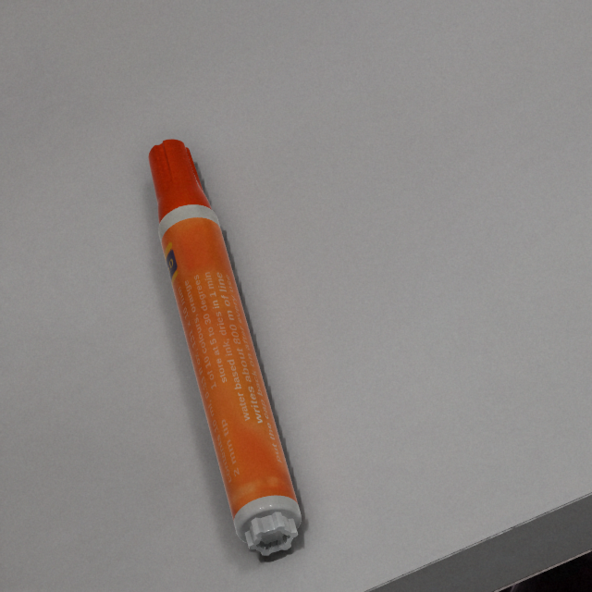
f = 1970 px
Compare the point at <437, 52> with the point at <531, 538>: which one is closer to the camera? Answer in a sentence.

The closer one is the point at <531, 538>.

What distance separates the point at <186, 14> from the camera? Answer in a sentence.

The camera is 58.9 cm from the point at <186, 14>.

At what distance from the camera does the orange marker at <227, 378> appear? Tell me briefly.

48.4 cm.

Estimate the camera's range to the point at <314, 184>. Tell me briefly.

About 53.2 cm from the camera.

Find the distance between the orange marker at <227, 378> and the point at <437, 52>. Tell me briefly.

roughly 12.0 cm

Estimate the distance from the camera to the point at <299, 415>. Tell me briefly.

Somewhere near 49.0 cm.

What's the range from the camera to the point at <375, 530>? Tell me briefly.

46.3 cm from the camera.

